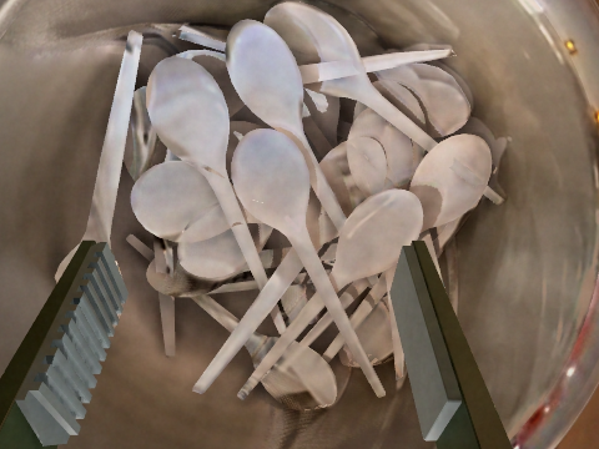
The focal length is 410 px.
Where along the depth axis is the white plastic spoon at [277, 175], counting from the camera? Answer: The depth is 22.3 centimetres.
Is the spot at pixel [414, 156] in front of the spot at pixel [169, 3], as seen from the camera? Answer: no
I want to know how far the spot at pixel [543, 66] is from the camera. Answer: Around 18.8 centimetres.
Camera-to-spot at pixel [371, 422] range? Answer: The spot at pixel [371, 422] sits about 23.9 centimetres away.
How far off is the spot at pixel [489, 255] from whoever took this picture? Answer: About 24.7 centimetres from the camera.
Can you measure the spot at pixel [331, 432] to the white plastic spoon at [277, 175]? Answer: 15.3 centimetres
